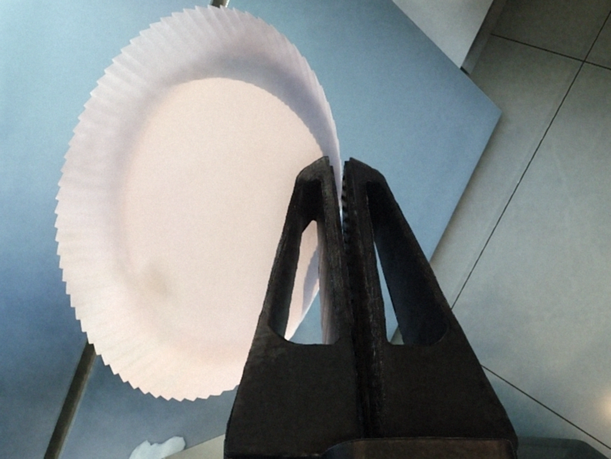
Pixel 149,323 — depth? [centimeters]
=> Approx. 17.0 cm
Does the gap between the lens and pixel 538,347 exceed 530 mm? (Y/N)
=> Y
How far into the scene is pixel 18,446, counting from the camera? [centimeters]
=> Approx. 48.0 cm
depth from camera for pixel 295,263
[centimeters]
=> Approx. 10.9 cm
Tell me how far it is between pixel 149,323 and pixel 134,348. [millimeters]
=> Approx. 10 mm
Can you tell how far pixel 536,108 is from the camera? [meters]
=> Approx. 1.051 m
